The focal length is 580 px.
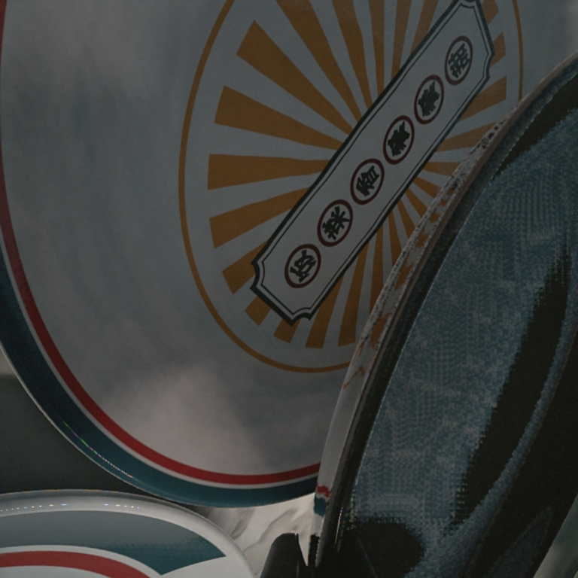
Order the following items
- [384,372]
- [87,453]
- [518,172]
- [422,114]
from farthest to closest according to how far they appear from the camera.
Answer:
[422,114], [518,172], [87,453], [384,372]

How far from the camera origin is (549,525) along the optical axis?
179 millimetres

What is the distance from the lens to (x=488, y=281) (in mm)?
125

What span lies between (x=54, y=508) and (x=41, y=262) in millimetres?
43

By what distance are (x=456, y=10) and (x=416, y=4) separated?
0.015 metres

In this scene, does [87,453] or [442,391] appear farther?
[442,391]

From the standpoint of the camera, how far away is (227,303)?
12.4 centimetres

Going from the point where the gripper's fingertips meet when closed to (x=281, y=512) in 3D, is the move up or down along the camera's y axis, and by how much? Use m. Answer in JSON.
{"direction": "down", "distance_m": 0.024}

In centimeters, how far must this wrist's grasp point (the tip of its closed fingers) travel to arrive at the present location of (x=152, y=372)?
4.5

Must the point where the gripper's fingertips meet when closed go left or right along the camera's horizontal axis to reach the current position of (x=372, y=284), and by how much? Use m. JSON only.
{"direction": "right", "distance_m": 0.018}

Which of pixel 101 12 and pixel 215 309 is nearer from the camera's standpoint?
pixel 101 12

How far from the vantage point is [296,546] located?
0.090m

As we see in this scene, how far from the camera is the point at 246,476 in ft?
0.436

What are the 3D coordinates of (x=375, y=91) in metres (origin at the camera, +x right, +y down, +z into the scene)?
(0.019, -0.044, 0.129)

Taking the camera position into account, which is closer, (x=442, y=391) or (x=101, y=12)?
(x=101, y=12)

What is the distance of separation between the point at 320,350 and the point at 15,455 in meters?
0.073

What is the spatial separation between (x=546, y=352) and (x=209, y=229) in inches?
4.35

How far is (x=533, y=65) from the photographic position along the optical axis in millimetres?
162

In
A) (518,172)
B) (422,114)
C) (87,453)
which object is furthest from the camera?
(422,114)

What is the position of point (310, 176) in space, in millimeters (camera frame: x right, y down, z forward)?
(5, -24, 126)

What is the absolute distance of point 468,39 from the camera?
0.468ft

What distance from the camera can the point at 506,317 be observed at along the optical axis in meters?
0.138

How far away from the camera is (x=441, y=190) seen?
8.6cm

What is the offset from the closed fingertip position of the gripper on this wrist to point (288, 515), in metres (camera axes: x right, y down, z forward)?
(-0.004, 0.026, 0.088)

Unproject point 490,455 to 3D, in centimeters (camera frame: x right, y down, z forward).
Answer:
(5.6, 4.6, 16.2)

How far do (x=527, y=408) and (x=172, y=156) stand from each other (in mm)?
129
